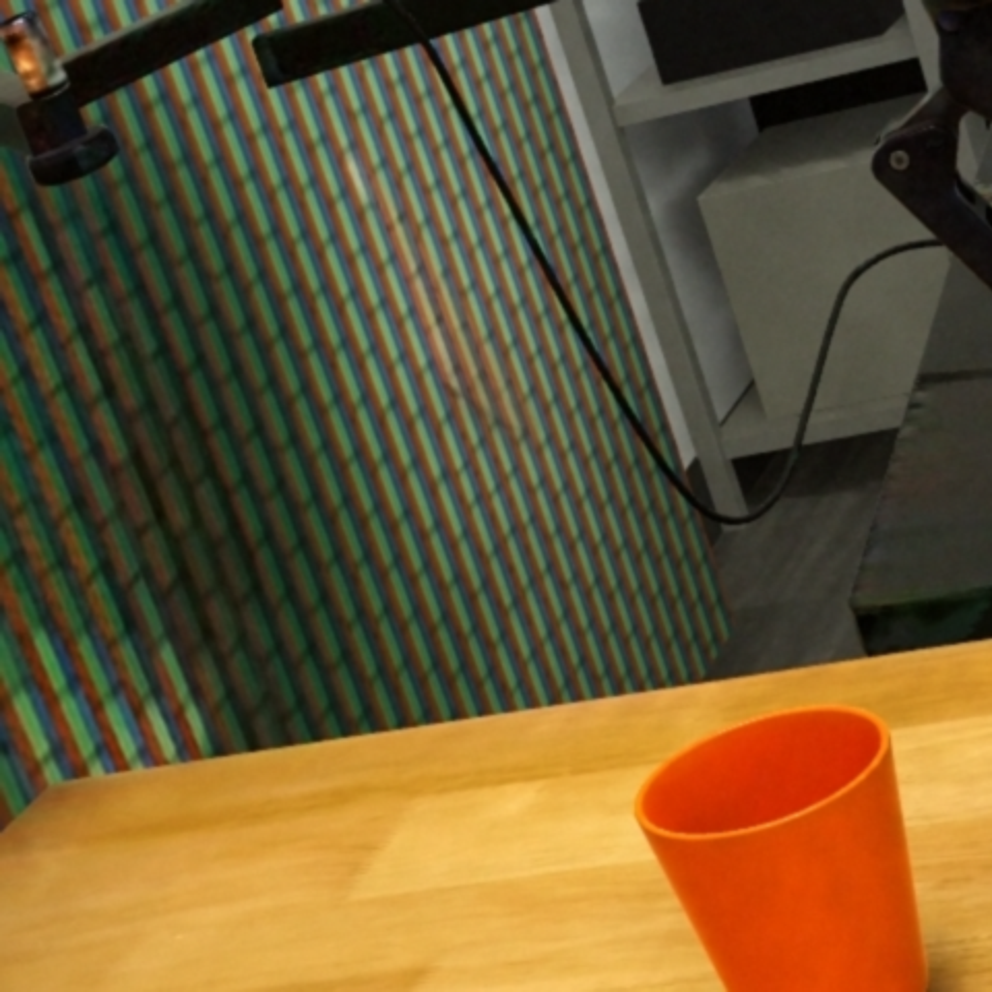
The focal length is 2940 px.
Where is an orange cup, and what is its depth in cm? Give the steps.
Pixel: (784, 883)
Edge pixels: (669, 880), (906, 842)
Size in the image = √((906 − 669)² + (880 − 842)²) = 240 px
Physical size ≈ 7.0 cm
Depth = focal length × physical size / size in the image = 2940 × 7.0 / 240 = 85.8 cm
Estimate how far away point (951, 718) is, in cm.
105.8
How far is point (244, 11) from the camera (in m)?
1.61
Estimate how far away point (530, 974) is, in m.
0.97
